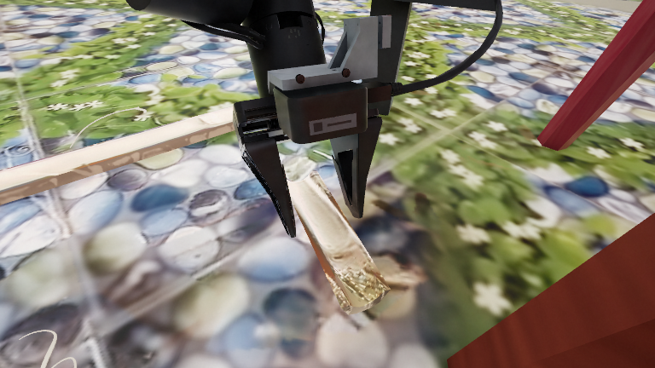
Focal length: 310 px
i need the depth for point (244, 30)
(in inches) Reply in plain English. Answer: The depth of point (244, 30) is 7.9 in.
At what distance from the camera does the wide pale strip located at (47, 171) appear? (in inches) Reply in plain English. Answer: The distance from the camera to the wide pale strip located at (47, 171) comes out to 11.2 in.
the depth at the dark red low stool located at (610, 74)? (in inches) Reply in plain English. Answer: From where the picture was taken, the dark red low stool located at (610, 74) is about 12.2 in away.
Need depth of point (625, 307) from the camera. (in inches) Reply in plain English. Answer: The camera is separated from point (625, 307) by 3.5 in.
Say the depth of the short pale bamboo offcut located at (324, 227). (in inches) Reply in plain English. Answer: The short pale bamboo offcut located at (324, 227) has a depth from the camera of 10.0 in.
